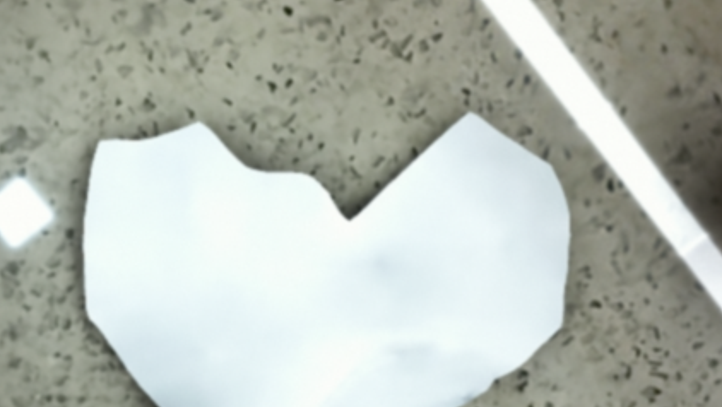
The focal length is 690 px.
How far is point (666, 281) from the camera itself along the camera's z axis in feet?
0.676

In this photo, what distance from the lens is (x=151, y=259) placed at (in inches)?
7.05

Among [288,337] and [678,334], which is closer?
[288,337]

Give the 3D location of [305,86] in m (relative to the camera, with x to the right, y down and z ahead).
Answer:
(-0.016, -0.032, 0.193)

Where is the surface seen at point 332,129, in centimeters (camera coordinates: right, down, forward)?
(-0.8, -2.1, 19.4)

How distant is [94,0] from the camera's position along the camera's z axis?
7.33 inches

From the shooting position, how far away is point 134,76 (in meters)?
0.188

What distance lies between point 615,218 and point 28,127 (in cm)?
16.6

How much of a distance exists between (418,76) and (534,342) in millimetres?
79

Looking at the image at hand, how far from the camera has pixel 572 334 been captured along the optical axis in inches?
8.05

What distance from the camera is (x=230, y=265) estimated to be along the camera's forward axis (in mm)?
179

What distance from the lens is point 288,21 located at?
192mm

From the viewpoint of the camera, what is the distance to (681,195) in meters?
0.205

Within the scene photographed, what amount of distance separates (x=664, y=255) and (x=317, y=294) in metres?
0.100

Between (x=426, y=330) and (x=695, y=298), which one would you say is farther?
(x=695, y=298)

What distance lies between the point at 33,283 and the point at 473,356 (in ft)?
0.407

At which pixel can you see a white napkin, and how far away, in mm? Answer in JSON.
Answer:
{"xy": [307, 294], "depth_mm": 184}
